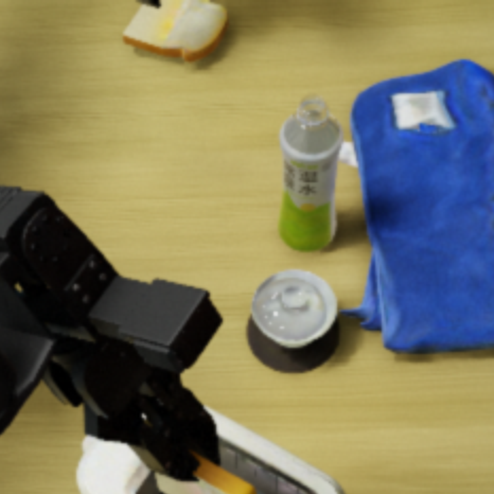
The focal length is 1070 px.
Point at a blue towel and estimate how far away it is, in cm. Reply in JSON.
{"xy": [435, 291], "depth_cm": 112.3}
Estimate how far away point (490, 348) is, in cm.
111.9
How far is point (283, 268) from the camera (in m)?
1.200
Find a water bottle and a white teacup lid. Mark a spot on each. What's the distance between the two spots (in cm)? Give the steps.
Water bottle: at (314, 168), depth ≈ 106.6 cm
White teacup lid: at (278, 306), depth ≈ 110.0 cm
Difference in the image plane ≈ 13.8 cm
Depth difference = 110.0 − 106.6 = 3.4 cm
Straight-line distance = √(difference in the image plane² + depth difference²) = √(13.8² + 3.4²) = 14.2 cm
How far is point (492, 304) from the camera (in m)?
1.103
